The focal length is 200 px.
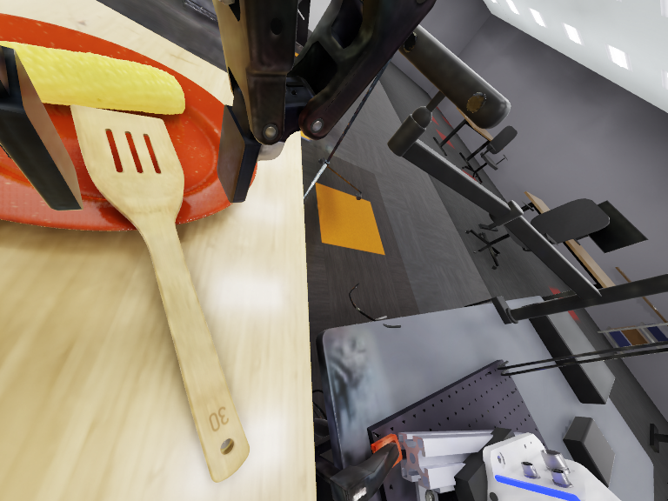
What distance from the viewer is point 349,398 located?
0.291m

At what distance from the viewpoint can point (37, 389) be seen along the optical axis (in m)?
0.113

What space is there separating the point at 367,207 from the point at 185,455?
1.932 m

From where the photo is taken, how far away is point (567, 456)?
18.82 inches

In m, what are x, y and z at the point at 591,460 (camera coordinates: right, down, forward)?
(0.589, 0.482, 0.458)

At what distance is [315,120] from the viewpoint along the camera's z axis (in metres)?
0.078

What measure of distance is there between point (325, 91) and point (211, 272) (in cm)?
18.1

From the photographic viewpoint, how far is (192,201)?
0.195m

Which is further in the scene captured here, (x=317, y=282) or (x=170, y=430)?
(x=317, y=282)

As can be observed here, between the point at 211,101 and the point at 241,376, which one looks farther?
the point at 211,101

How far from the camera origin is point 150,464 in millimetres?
120

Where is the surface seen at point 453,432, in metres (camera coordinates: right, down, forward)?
(0.189, 0.288, 0.316)

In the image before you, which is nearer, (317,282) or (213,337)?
(213,337)

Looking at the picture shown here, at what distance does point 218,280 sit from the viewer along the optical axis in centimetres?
18.9

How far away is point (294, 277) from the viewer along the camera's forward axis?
0.763 feet

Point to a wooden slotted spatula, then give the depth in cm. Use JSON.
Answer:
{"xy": [211, 415], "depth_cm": 13.4}

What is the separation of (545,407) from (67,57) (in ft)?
3.430

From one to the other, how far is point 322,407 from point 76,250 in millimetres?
1064
